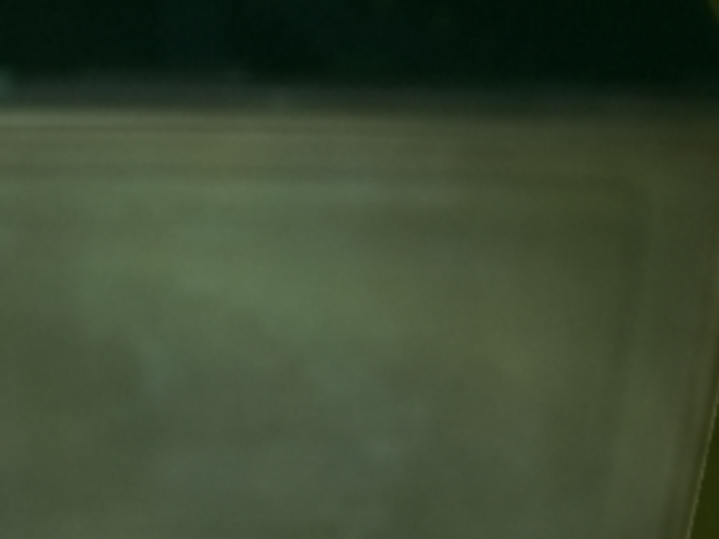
Input: Tell me the distance between the camera and the gray block @ x=321, y=225. Give it in mm.
Output: Maybe 76mm.
Input: what depth is the spot at x=50, y=524 at
Give it in mm.
Output: Approximately 86mm.
Input: Checking: how far is the spot at x=3, y=42 from my camera right now, in mm?
Output: It's roughly 76mm from the lens.
Input: How far away from the viewer does the spot at x=428, y=350 sit, in mm?
Output: Maybe 80mm.
Input: does the spot at x=358, y=279 exceed 49mm in distance from the camera
(Y/N)
Output: Y
Input: Find the distance between the spot at x=649, y=118 and the camera. Give it in mm.
Output: It's 74mm away.
Input: What is the direct line distance between the spot at x=358, y=279 and the gray block @ x=321, y=225, in mm?
Output: roughly 4mm
